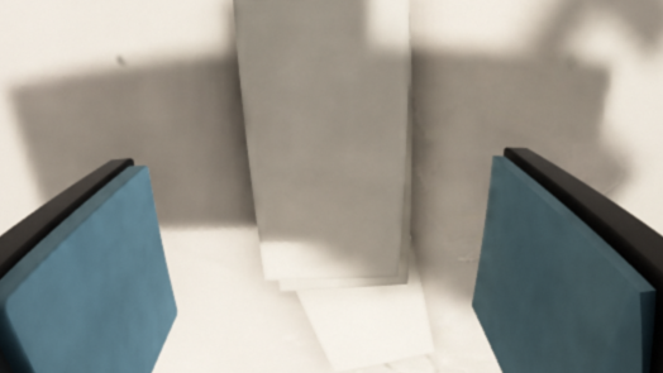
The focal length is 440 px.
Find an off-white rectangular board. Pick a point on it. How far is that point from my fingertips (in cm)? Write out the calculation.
Where the fingertips would meet: pixel (319, 240), depth ≈ 7.0 cm
Off-white rectangular board: pixel (319, 171), depth ≈ 10.1 cm
Forward = object depth − fingertip depth = 10.1 − 7.0 = 3.1 cm
Right of the fingertips ≈ 0.0 cm
Down from the fingertips ≈ -1.5 cm
Distance = √(forward² + right² + down²) = √(3.1² + 0.0² + (-1.5)²) = 3.4 cm
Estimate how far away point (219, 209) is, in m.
0.12
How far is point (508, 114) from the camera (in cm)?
10.0
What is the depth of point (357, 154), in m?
0.10
